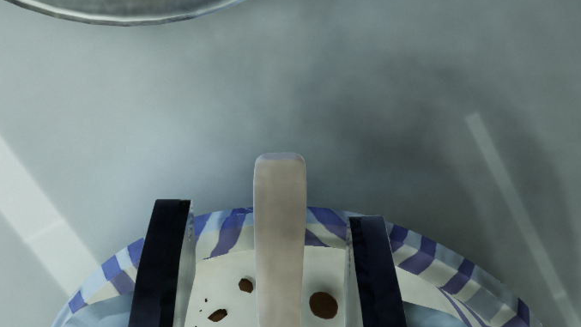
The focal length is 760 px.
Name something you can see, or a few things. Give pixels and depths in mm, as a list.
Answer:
- spoon (269,213): 167 mm
- coffee bean (321,305): 222 mm

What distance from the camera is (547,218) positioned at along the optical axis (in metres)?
0.219

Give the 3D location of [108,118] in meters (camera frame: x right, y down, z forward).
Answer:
(-0.049, -0.012, 0.206)

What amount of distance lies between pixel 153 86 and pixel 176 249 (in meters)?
0.074

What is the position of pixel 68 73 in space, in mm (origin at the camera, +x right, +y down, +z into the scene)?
(-59, -24, 201)

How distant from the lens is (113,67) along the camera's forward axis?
0.200 meters

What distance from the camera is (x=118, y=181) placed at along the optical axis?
214mm

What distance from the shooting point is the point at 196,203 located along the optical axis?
0.217m

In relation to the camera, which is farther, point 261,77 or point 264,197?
point 261,77

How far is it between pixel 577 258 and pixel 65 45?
15.7 cm

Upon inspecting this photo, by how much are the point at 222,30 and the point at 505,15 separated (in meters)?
0.073

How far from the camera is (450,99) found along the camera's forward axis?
20.4 centimetres

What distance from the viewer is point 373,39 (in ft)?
0.647

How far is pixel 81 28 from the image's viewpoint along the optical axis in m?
0.196

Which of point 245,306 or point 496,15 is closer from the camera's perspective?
point 496,15

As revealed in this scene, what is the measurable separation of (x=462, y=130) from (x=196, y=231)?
0.078 metres

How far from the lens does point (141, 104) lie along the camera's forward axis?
0.671ft

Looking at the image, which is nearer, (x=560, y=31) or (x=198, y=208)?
(x=560, y=31)
